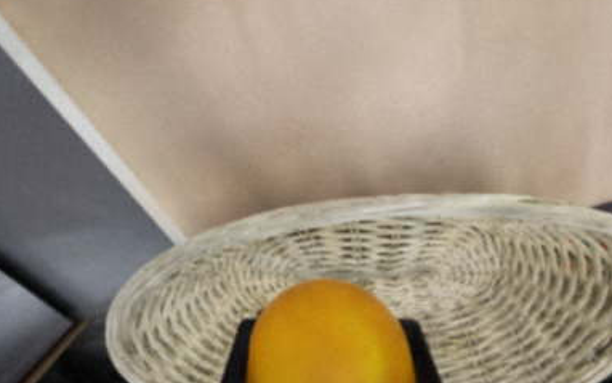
Question: Which is further into the scene, the pale yellow basket at [564, 306] or pixel [510, 93]?
Answer: The pale yellow basket at [564, 306].

Question: Which is further into the scene, pixel [503, 314] or pixel [609, 356]?
Answer: Pixel [503, 314].

Question: Which is further into the scene, pixel [330, 56] or pixel [85, 130]?
Answer: Pixel [85, 130].

Question: Could you estimate how far pixel [204, 170] is from the camera? (Unit: cm) Round it.
Answer: About 13 cm.

